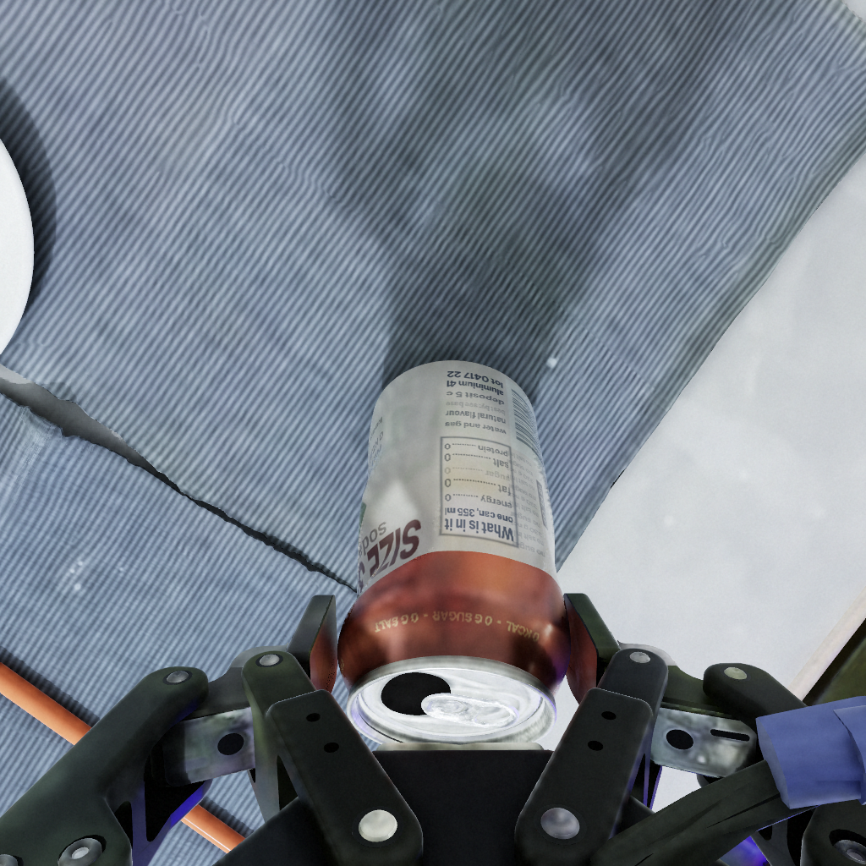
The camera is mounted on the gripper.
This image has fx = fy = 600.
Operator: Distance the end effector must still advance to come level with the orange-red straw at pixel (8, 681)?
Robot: 5.5 cm
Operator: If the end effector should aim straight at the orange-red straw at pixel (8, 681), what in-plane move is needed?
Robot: 17.9 cm left and 5.4 cm down
